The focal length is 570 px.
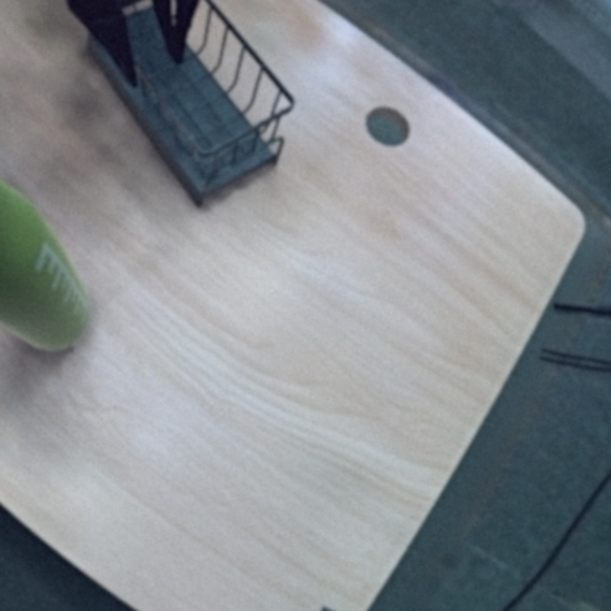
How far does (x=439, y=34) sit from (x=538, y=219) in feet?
3.820

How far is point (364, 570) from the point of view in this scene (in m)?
0.457

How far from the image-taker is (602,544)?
1.208 m

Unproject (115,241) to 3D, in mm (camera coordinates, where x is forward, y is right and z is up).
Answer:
(488, -171, 56)

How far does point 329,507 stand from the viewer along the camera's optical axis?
46.6cm

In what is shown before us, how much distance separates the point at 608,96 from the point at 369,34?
843 millimetres

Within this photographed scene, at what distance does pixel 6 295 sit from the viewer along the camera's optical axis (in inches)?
11.64

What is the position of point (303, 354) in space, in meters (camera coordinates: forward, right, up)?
(0.496, -0.002, -0.043)

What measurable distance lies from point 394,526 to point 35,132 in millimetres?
497

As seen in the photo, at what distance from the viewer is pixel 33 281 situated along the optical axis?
30.5 centimetres

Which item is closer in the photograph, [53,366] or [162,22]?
[162,22]

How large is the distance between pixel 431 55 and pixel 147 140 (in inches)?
47.67

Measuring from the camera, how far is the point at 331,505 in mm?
467

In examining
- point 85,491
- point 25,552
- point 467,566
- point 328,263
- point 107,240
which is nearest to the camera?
point 85,491

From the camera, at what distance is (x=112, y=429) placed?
450 mm

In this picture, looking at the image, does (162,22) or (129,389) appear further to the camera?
(129,389)

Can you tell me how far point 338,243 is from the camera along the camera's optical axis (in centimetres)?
52.8
